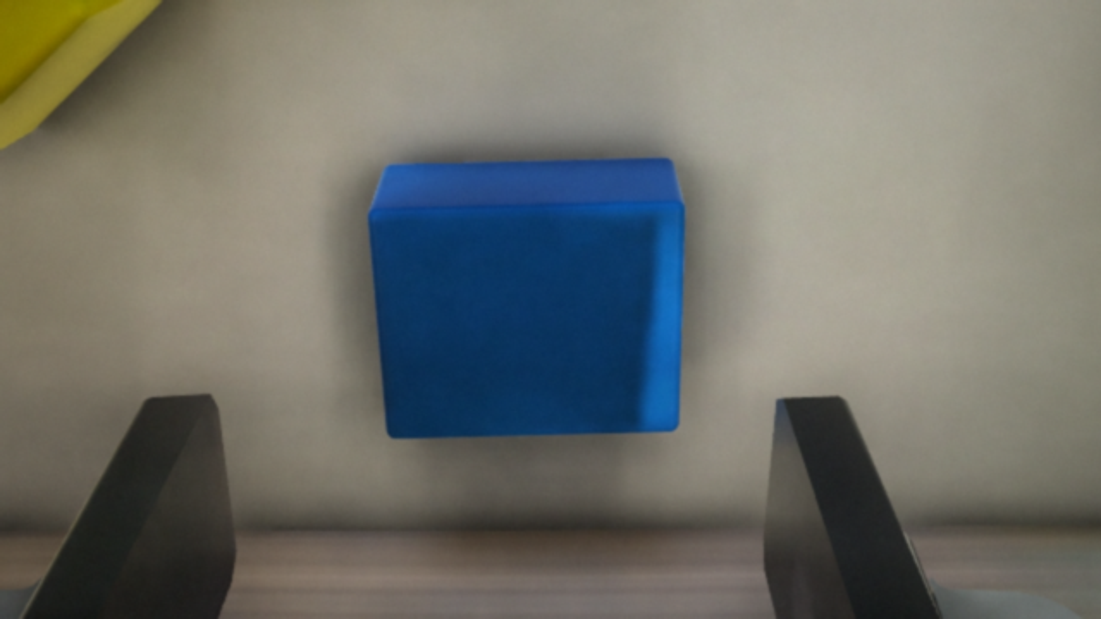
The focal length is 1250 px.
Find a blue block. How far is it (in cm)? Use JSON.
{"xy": [532, 260], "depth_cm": 13.9}
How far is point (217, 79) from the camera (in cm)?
14.6
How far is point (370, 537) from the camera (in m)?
0.17
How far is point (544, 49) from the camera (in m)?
0.14
